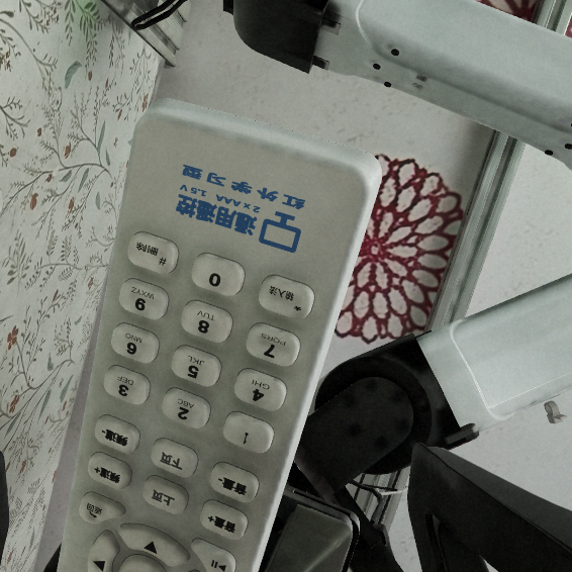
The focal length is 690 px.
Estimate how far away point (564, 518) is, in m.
0.088
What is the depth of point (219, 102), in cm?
76.5
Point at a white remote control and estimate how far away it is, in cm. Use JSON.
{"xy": [241, 335], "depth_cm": 14.0}
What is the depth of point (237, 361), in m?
0.142
